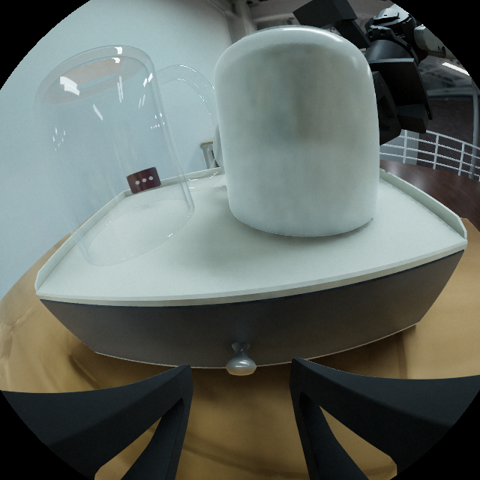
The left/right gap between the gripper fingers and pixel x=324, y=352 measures 44mm to the right.
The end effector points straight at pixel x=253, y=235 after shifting 5mm to the right and 56mm up.
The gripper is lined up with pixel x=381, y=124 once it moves 128mm to the right and 160mm up.
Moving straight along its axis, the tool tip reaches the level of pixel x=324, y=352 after 20mm.
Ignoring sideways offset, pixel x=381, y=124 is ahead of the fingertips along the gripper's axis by 53mm.
